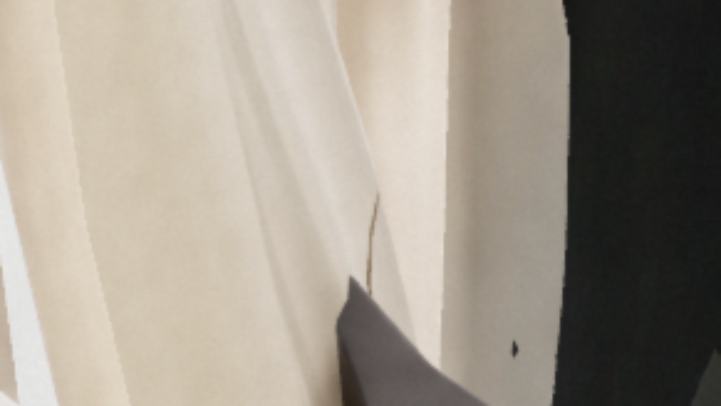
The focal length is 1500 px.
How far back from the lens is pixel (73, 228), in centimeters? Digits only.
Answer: 8.4
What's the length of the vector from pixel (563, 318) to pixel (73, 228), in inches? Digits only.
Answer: 26.0
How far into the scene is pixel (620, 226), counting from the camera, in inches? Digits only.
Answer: 27.7
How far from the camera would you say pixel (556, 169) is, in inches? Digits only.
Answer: 27.0
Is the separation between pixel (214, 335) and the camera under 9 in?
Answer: Yes
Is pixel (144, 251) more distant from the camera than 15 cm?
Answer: No
